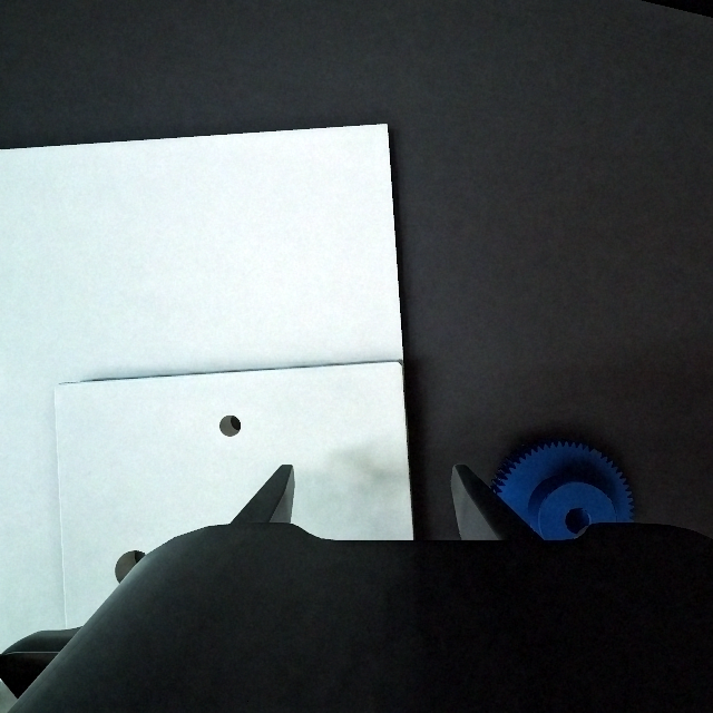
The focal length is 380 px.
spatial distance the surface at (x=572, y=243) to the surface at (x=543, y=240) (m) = 0.014
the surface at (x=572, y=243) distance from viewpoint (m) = 0.181
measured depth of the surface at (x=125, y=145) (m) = 0.177
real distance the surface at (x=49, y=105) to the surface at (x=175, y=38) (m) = 0.070
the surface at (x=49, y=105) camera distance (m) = 0.184
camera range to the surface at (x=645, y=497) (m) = 0.179
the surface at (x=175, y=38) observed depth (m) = 0.184
